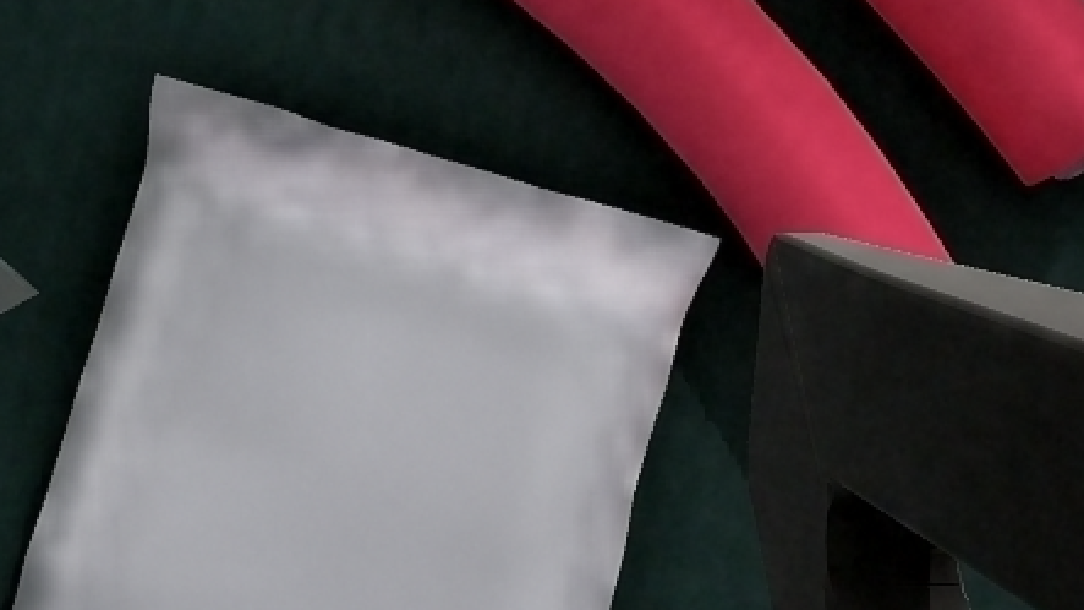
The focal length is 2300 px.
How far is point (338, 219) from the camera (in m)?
0.20
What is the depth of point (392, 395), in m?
0.20
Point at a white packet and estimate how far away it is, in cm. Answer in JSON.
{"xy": [387, 488], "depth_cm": 19.8}
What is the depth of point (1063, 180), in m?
0.22
